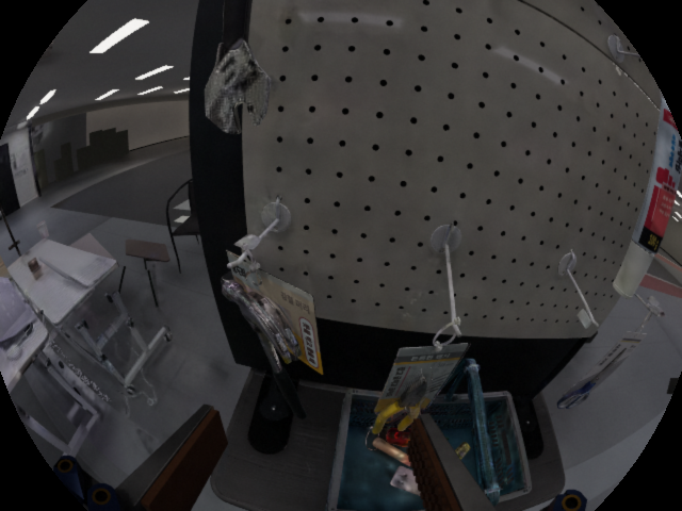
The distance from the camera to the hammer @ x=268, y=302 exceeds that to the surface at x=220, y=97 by 100 millimeters.
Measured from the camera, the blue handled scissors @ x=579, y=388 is 242 millimeters away.
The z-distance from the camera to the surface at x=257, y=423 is 391 millimeters.
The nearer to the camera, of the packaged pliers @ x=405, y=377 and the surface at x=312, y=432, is the packaged pliers @ x=405, y=377.
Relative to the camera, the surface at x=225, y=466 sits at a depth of 301 millimeters.
